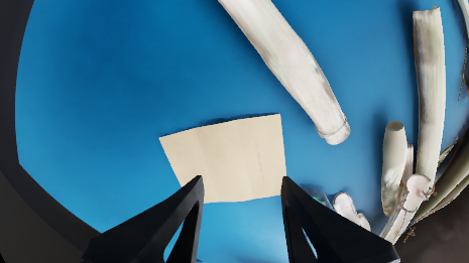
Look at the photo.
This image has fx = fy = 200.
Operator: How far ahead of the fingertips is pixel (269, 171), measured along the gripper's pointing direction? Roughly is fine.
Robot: 5 centimetres.
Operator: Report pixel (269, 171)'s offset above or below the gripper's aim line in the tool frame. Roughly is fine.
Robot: Move 3 centimetres down.
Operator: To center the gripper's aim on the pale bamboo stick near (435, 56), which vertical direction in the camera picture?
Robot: Up.
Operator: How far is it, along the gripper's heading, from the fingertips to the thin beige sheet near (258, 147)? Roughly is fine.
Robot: 4 centimetres.
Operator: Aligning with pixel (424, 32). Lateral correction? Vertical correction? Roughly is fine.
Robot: Right by 13 centimetres and up by 10 centimetres.
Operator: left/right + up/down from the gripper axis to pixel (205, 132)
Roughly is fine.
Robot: Left by 3 centimetres and up by 1 centimetre.
